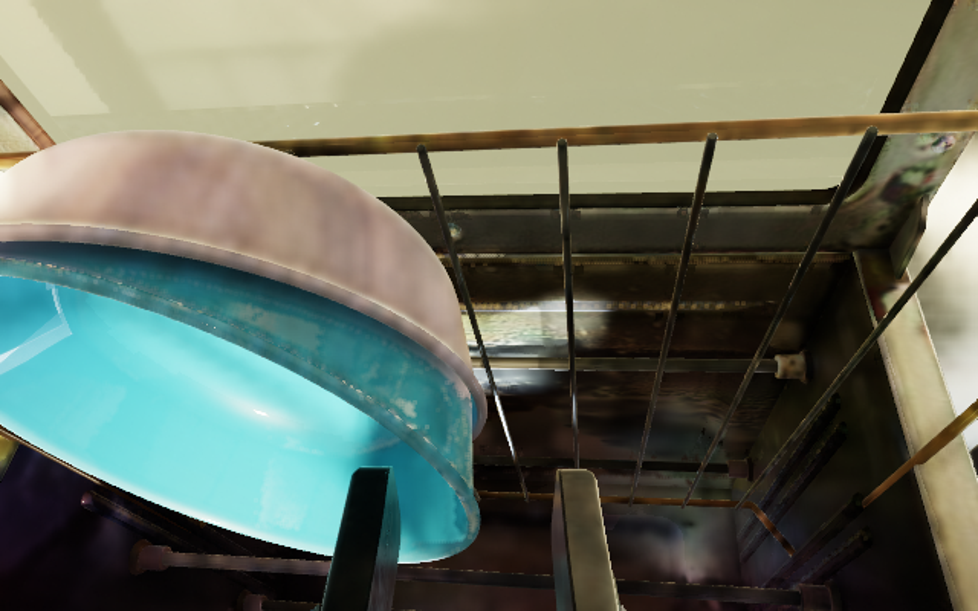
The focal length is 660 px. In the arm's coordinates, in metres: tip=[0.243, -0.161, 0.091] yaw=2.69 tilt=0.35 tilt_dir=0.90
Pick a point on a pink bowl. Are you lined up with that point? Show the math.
Pink bowl: at (246, 214)
Where the gripper would land: (482, 409)
Gap right in the image: about -0.037 m
Gap up in the image: about 0.049 m
Image right, in the arm's axes = (cos(yaw), sin(yaw)) = (cos(2.69), sin(2.69)) = (-0.900, 0.436)
Image up, in the arm's axes = (-sin(yaw), cos(yaw)) = (-0.436, -0.900)
Move = gap right * image right + gap up * image up = -0.037 * (-0.900, 0.436) + 0.049 * (-0.436, -0.900) = (0.012, -0.060) m
Goal = tip + move = (0.243, -0.161) + (0.012, -0.060) = (0.255, -0.221) m
Length of the move = sqrt(0.012^2 + (-0.060)^2) = 0.061 m
Lined up (within 0.02 m)? 0.061 >= 0.02, so no
